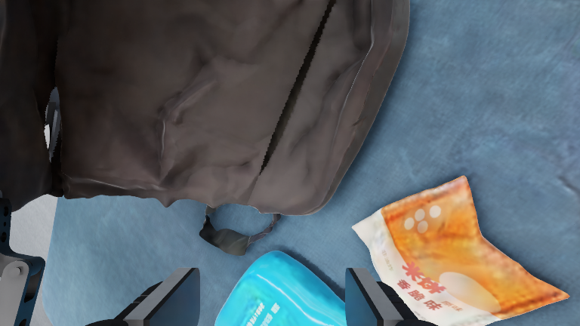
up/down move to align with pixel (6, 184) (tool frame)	3 cm up
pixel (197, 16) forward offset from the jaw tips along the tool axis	13 cm
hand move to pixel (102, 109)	15 cm left, then 9 cm up, then 14 cm forward
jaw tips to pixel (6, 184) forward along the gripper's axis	10 cm
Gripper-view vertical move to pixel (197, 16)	up
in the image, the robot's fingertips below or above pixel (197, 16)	below
